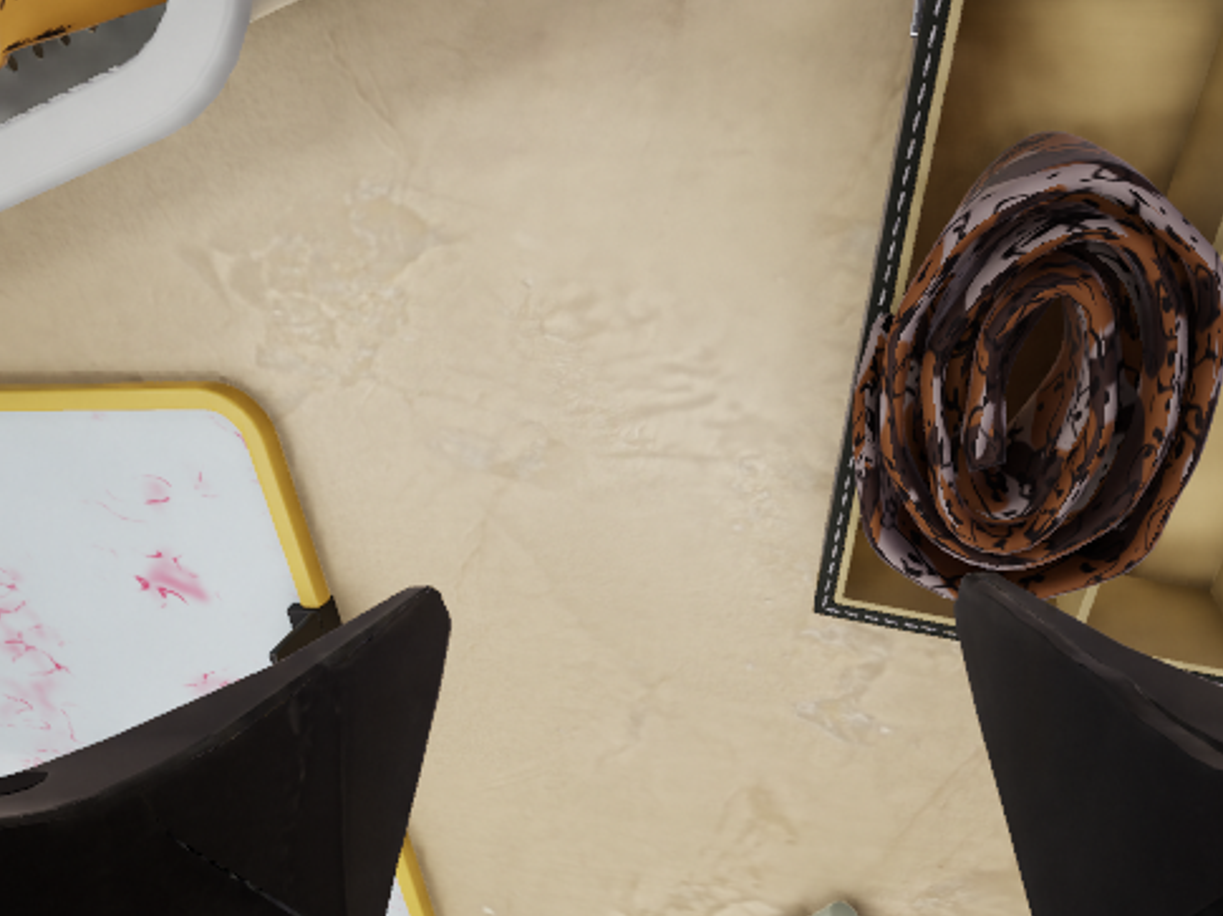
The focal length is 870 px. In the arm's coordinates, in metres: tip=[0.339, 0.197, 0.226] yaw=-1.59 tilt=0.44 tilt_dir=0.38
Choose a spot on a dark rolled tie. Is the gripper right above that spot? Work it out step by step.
Dark rolled tie: pixel (1080, 518)
Going straight down, the gripper lands at: (792, 317)
Error right in the picture ≈ 0.073 m
Error up in the picture ≈ -0.024 m
Picture right, in the arm's axes = (cos(yaw), sin(yaw)) = (cos(-1.59), sin(-1.59)) = (-0.019, -1.000)
Picture up, in the arm's axes = (-sin(yaw), cos(yaw)) = (1.000, -0.019)
Move = error right × picture right + error up × picture up = 0.073 × (-0.019, -1.000) + (-0.024) × (1.000, -0.019) = (-0.025, -0.073) m
Goal = tip + move = (0.339, 0.197) + (-0.025, -0.073) = (0.314, 0.124) m
Distance to move = √((-0.025)² + (-0.073)²) = 0.077 m
Lined up (within 0.02 m)? 0.077 ≥ 0.02, so no
